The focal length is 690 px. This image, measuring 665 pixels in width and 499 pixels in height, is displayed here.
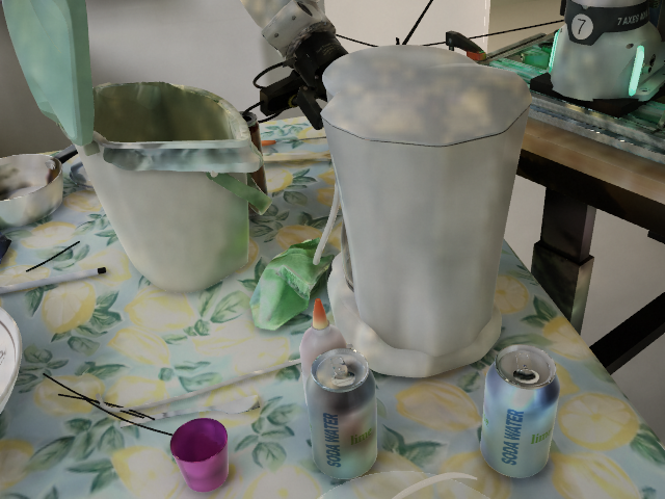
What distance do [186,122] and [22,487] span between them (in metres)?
0.537

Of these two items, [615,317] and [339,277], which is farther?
[615,317]

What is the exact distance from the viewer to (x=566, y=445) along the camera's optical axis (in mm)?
693

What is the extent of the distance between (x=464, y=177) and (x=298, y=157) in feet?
2.072

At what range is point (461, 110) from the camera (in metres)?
0.625

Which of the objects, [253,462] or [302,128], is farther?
[302,128]

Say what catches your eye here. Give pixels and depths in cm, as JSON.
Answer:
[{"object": "green cloth", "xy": [271, 300], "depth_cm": 88.4}, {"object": "white plastic utensil", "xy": [244, 403], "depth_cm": 75.9}, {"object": "purple cup", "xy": [200, 466], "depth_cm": 63.9}, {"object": "soda can", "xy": [515, 383], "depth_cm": 60.4}]

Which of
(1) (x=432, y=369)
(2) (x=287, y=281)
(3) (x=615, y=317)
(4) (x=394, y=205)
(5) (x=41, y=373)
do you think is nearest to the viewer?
(4) (x=394, y=205)

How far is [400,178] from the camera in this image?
0.632m

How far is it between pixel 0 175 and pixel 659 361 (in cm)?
161.3

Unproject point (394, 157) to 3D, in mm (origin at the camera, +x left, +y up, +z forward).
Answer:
(-55, 82, 619)

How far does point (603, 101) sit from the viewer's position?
3.520ft

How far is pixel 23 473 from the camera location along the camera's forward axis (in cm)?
70.2

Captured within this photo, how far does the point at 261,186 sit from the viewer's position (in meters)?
1.062

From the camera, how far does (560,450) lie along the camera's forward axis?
2.258 ft

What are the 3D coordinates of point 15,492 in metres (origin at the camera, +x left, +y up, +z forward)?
(0.314, -0.240, 0.684)

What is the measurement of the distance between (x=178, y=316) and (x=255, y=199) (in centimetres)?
18.3

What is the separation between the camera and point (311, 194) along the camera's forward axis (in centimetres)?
113.2
